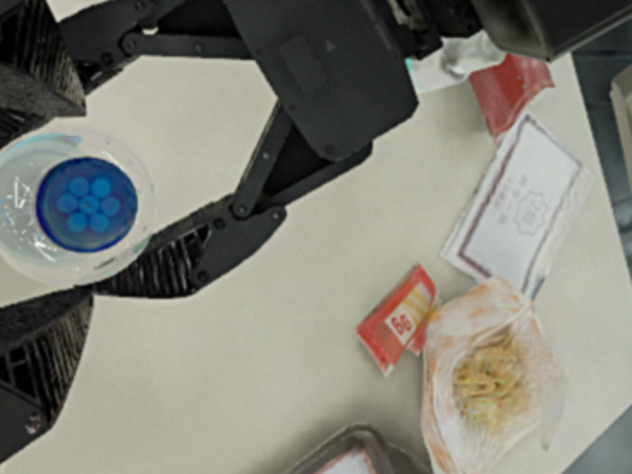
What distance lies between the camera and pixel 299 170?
0.830ft

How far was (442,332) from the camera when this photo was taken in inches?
19.74

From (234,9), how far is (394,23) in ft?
0.198

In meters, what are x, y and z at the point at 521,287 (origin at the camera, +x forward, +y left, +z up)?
(0.578, -0.199, -0.048)

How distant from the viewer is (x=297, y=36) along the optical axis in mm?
212

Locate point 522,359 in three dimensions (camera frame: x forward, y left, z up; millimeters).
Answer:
(533, -183, -107)

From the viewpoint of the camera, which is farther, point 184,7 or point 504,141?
point 504,141

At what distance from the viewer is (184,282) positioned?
25.6cm

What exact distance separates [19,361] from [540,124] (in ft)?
1.796

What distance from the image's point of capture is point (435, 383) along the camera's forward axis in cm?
48.9

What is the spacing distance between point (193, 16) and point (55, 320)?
13.2 centimetres

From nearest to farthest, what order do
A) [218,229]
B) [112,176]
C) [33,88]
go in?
[33,88] → [112,176] → [218,229]

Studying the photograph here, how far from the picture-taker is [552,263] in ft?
1.961

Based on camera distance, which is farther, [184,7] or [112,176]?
[184,7]

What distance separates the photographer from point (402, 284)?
50.8 centimetres

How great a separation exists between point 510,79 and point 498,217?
129 millimetres

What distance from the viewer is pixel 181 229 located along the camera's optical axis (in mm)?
254
